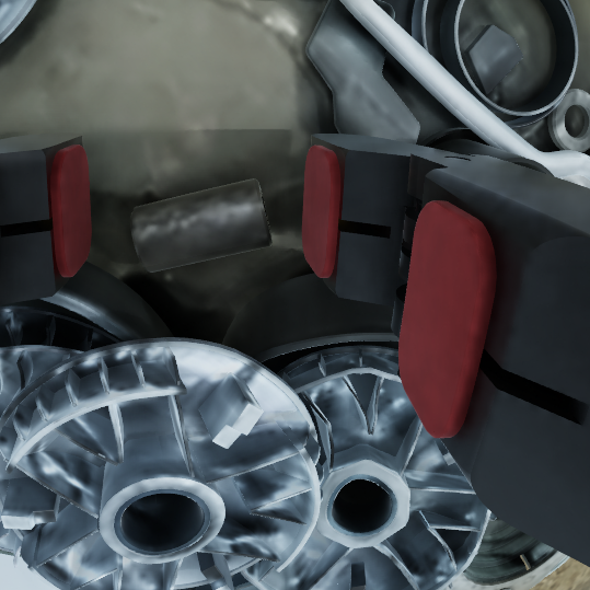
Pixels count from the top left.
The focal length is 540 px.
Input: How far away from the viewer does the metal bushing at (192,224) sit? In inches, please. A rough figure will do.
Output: 7 inches
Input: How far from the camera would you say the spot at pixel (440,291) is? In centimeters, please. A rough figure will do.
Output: 8 centimeters
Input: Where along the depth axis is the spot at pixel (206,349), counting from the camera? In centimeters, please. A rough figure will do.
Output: 15 centimeters
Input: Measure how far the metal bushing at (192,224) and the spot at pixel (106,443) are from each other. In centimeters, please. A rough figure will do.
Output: 7 centimeters
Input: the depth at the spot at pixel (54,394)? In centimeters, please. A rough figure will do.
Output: 14 centimeters
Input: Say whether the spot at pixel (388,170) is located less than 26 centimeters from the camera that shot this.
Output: Yes
